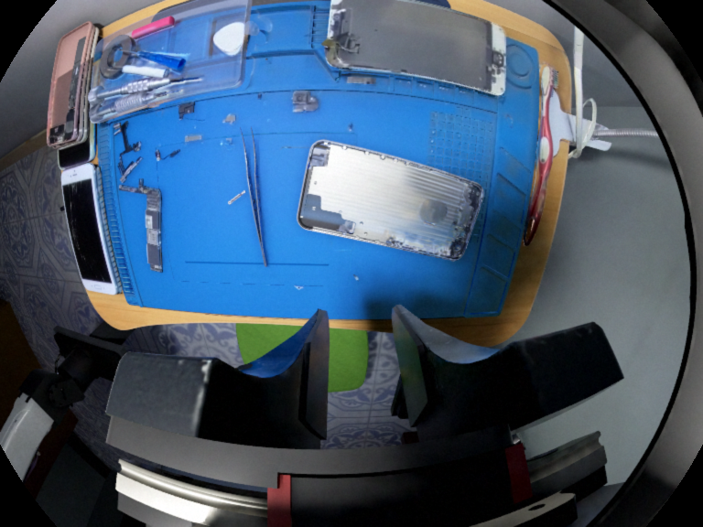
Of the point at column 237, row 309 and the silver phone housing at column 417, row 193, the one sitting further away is the point at column 237, row 309.
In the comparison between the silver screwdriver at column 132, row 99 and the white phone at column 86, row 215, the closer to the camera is the silver screwdriver.
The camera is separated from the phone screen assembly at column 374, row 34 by 15.8 centimetres.
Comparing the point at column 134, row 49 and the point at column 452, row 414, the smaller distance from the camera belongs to the point at column 452, row 414.
